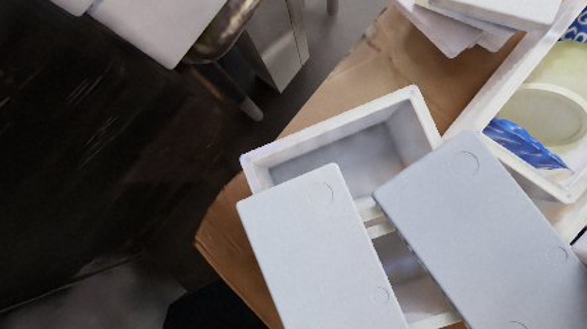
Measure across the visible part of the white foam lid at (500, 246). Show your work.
Physical span: about 14.5 cm
Opposite edges: (441, 290), (542, 215)
Span in the image = sqrt((542 - 441)^2 + (290 - 215)^2) = 126 px
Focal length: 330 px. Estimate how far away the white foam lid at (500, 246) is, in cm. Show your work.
Depth = focal length * physical span / span in the image = 330 * 14.5 / 126 = 38.0 cm
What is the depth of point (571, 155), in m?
0.44
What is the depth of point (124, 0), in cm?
36.6
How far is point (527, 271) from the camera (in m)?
0.38
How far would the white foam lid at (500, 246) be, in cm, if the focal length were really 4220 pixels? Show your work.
Depth = focal length * physical span / span in the image = 4220 * 14.5 / 126 = 485.6 cm
